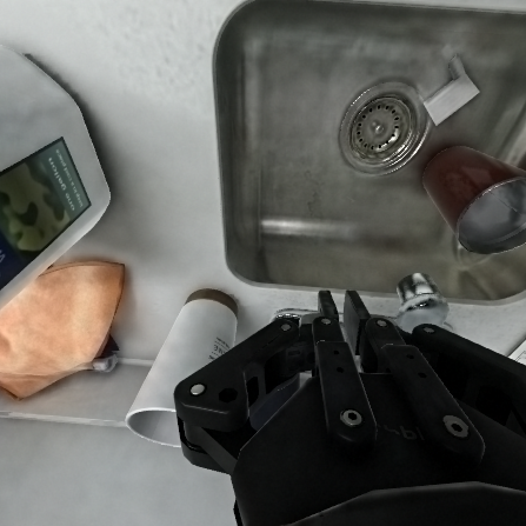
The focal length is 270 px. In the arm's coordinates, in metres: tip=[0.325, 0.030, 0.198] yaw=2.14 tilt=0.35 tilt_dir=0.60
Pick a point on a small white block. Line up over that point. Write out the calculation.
Small white block: at (463, 90)
Where the gripper would land: (312, 158)
Error right in the image ≈ 0.171 m
Error up in the image ≈ 0.080 m
Image right, in the arm's axes = (cos(yaw), sin(yaw)) = (cos(2.14), sin(2.14)) = (-0.539, 0.842)
Image up, in the arm's axes = (-sin(yaw), cos(yaw)) = (-0.842, -0.539)
Move = error right × image right + error up × image up = 0.171 × (-0.539, 0.842) + 0.080 × (-0.842, -0.539) = (-0.160, 0.101) m
Target = tip + move = (0.325, 0.030) + (-0.160, 0.101) = (0.165, 0.131) m
Length of the move = √((-0.160)² + 0.101²) = 0.189 m
Lined up before the move (within 0.02 m)? 0.189 ≥ 0.02, so no
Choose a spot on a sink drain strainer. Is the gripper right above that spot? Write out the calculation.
Sink drain strainer: at (381, 124)
Where the gripper would land: (312, 158)
Error right in the image ≈ 0.097 m
Error up in the image ≈ 0.037 m
Image right, in the arm's axes = (cos(yaw), sin(yaw)) = (cos(2.14), sin(2.14)) = (-0.539, 0.842)
Image up, in the arm's axes = (-sin(yaw), cos(yaw)) = (-0.842, -0.539)
Move = error right × image right + error up × image up = 0.097 × (-0.539, 0.842) + 0.037 × (-0.842, -0.539) = (-0.083, 0.062) m
Target = tip + move = (0.325, 0.030) + (-0.083, 0.062) = (0.242, 0.092) m
Length of the move = √((-0.083)² + 0.062²) = 0.104 m
Lined up (within 0.02 m)? 0.104 ≥ 0.02, so no
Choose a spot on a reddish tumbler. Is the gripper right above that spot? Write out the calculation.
Reddish tumbler: at (497, 221)
Where the gripper would land: (312, 158)
Error right in the image ≈ 0.221 m
Error up in the image ≈ -0.045 m
Image right, in the arm's axes = (cos(yaw), sin(yaw)) = (cos(2.14), sin(2.14)) = (-0.539, 0.842)
Image up, in the arm's axes = (-sin(yaw), cos(yaw)) = (-0.842, -0.539)
Move = error right × image right + error up × image up = 0.221 × (-0.539, 0.842) + (-0.045) × (-0.842, -0.539) = (-0.081, 0.210) m
Target = tip + move = (0.325, 0.030) + (-0.081, 0.210) = (0.244, 0.240) m
Length of the move = √((-0.081)² + 0.210²) = 0.225 m
Lined up (within 0.02 m)? 0.225 ≥ 0.02, so no
